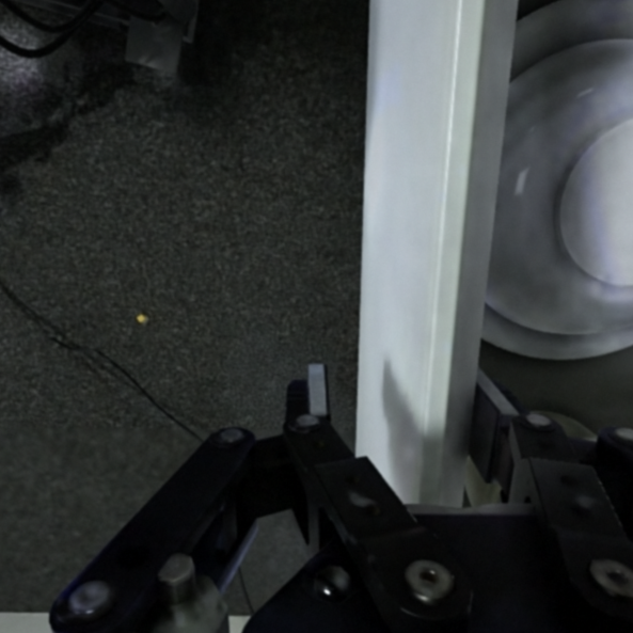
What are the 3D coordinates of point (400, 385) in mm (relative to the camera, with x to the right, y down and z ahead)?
(28, 23, 162)

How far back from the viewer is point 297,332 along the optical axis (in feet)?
3.264

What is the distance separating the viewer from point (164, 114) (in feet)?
2.894

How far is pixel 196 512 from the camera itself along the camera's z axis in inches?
3.45

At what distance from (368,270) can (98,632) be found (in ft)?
0.666

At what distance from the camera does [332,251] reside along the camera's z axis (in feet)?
3.122

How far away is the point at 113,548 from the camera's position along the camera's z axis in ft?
0.259

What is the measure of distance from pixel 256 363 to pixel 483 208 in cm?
91.3

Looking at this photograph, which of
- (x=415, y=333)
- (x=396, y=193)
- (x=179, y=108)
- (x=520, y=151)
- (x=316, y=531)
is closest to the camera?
(x=316, y=531)

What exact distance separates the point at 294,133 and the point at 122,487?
844 mm

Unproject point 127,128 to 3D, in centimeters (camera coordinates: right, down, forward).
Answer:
(-34.1, -33.8, 88.7)

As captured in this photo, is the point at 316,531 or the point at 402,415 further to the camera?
the point at 402,415

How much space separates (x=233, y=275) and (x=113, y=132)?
332 millimetres

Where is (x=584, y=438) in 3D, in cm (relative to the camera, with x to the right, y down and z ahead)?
(12.9, 5.9, 23.8)

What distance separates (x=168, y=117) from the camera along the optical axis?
88.3 centimetres

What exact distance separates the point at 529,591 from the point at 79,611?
66mm

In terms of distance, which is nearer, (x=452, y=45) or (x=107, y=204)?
(x=452, y=45)

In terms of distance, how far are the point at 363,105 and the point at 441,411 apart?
0.855 metres

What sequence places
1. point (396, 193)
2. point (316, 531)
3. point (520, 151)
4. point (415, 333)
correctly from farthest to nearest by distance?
point (520, 151) > point (396, 193) > point (415, 333) > point (316, 531)

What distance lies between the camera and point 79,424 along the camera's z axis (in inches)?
41.13

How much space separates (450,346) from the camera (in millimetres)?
123

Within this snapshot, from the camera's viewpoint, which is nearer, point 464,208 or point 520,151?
point 464,208

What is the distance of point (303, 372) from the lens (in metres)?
1.018
